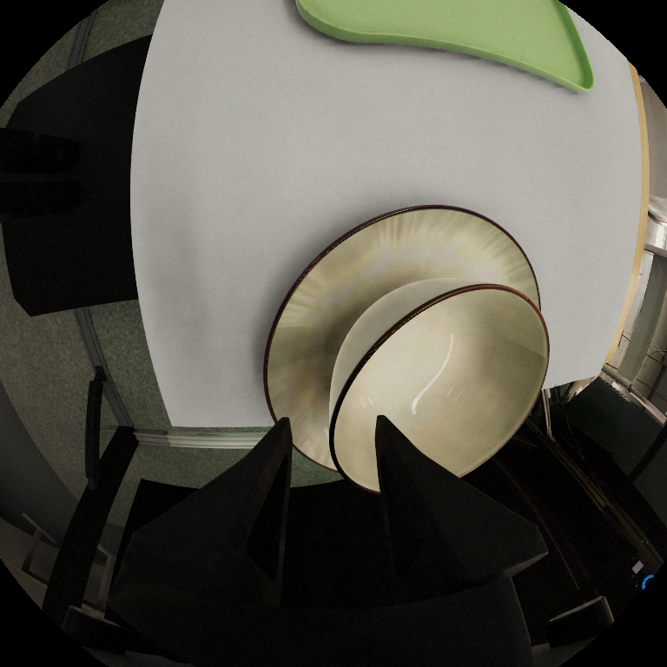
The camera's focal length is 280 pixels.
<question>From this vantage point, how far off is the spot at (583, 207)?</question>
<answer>15.5 centimeters</answer>
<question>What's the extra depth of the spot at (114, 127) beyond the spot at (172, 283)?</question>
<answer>18.2 centimeters</answer>
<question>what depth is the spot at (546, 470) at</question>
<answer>104.6 centimeters</answer>
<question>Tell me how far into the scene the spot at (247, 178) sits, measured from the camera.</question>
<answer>12.0 centimeters</answer>
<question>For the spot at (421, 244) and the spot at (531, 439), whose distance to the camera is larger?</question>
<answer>The spot at (531, 439)</answer>
